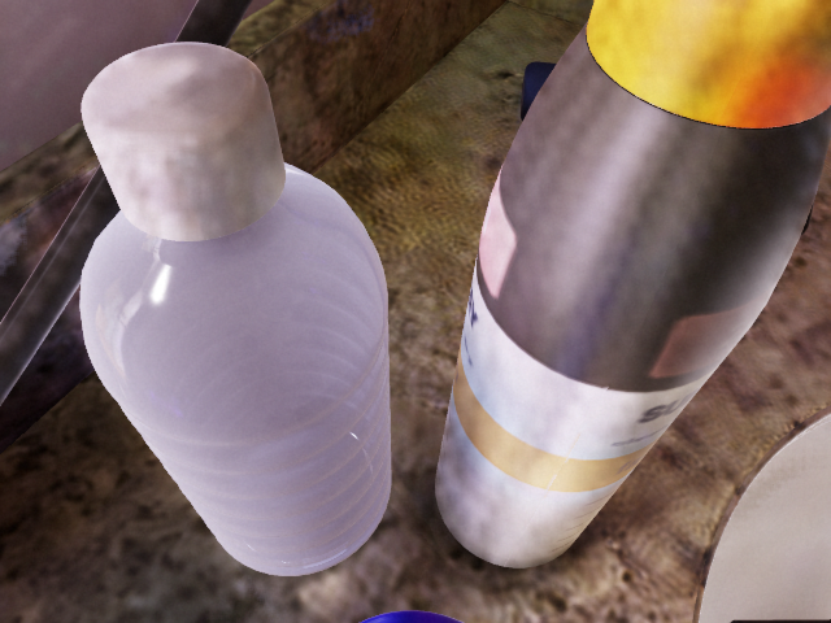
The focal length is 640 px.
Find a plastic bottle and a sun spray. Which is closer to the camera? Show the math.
Plastic bottle: pixel (251, 256), depth ≈ 10.8 cm
Sun spray: pixel (703, 177), depth ≈ 8.1 cm
Depths: 8.1 < 10.8
Closer: sun spray
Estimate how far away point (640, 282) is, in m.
0.092
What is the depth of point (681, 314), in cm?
9.5
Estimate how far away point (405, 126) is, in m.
0.344
